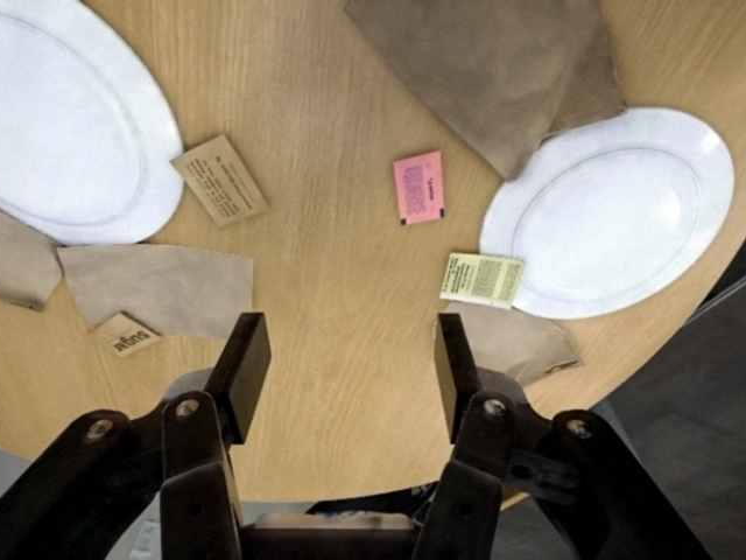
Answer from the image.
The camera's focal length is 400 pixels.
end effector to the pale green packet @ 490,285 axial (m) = 0.18
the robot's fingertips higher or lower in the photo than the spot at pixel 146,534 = higher
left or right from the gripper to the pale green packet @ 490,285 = right
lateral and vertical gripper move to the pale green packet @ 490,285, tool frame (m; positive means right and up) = +0.11, -0.09
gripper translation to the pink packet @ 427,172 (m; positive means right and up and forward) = +0.05, +0.01, +0.17
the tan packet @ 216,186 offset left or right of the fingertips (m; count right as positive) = -0.11
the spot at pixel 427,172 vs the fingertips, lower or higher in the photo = higher
